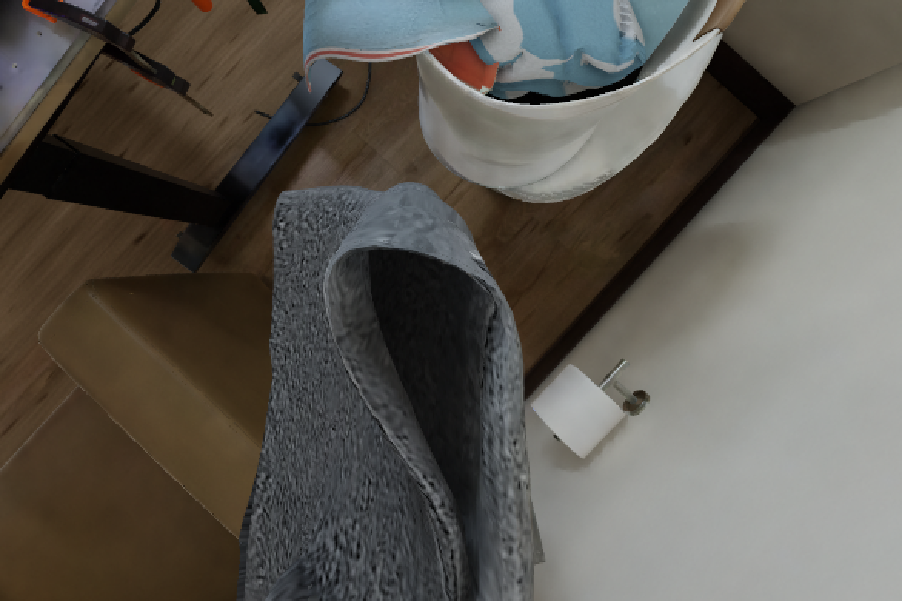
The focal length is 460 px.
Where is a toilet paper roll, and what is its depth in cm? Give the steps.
Location: (561, 410)
Edge pixels: (555, 432), (599, 388)
Apparent size = sqrt((599 - 555)^2 + (432 - 388)^2) = 62 px
Real size: about 10.2 cm
Distance from the camera = focal length * real size / apparent size = 460 * 10.2 / 62 = 75.7 cm
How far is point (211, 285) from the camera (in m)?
0.892
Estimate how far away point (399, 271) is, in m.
0.105
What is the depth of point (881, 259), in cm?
59.5
